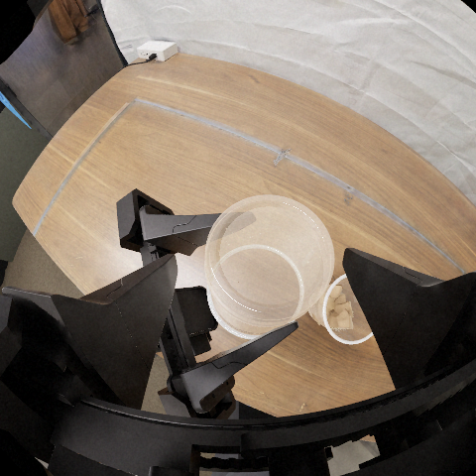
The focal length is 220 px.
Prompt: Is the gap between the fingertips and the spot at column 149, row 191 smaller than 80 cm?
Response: Yes.

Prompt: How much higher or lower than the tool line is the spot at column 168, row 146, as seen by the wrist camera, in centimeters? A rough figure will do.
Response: up: 7

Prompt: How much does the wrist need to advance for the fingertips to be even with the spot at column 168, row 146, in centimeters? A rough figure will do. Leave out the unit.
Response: 40

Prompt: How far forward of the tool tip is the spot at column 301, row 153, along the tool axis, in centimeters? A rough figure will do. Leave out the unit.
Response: 39

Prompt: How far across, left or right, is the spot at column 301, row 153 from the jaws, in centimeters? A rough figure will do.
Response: right: 12

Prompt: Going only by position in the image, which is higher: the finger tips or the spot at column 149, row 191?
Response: The spot at column 149, row 191.

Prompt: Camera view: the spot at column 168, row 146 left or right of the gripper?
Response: left

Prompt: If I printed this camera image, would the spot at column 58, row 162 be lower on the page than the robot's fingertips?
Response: No.

